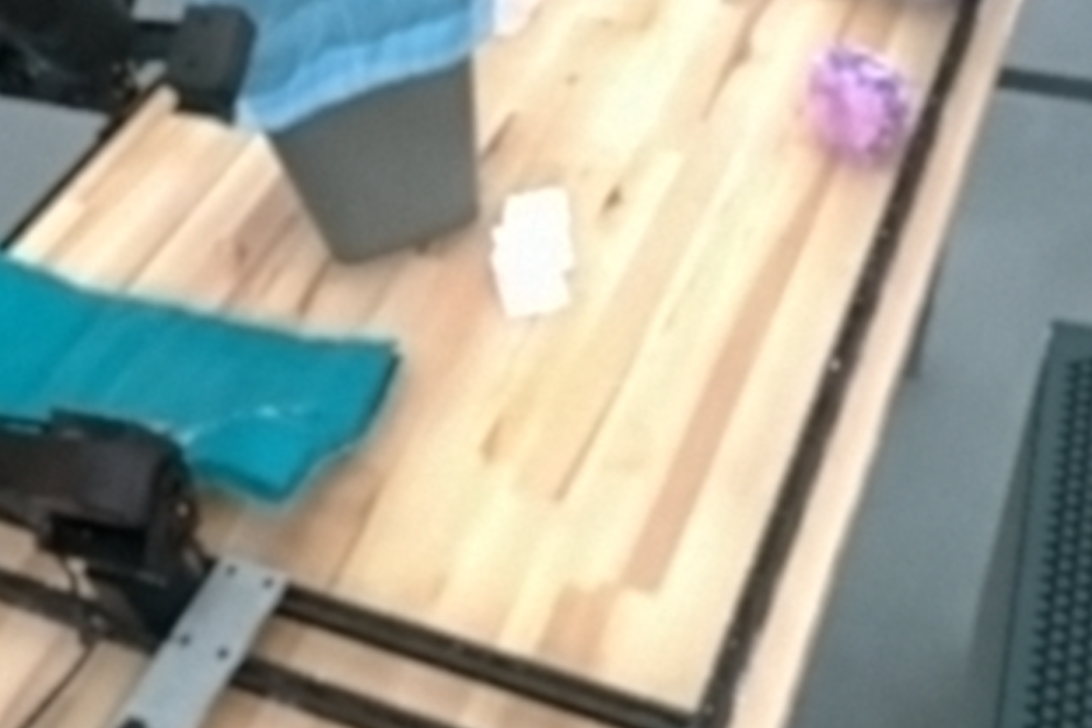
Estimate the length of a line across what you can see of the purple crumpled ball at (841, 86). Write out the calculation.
Actual size ≈ 9.2 cm
Edges: (815, 56), (889, 139)
Apparent size = √((889 - 815)² + (139 - 56)²) = 111 px
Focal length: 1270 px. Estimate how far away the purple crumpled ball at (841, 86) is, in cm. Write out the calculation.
Depth = focal length × actual size / apparent size = 1270 × 9.2 / 111 = 105.3 cm
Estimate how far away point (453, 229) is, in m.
1.061
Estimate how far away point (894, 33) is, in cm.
117.5
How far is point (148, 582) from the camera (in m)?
0.791
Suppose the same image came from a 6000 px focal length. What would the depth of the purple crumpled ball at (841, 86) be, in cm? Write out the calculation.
Depth = focal length × actual size / apparent size = 6000 × 9.2 / 111 = 497.3 cm
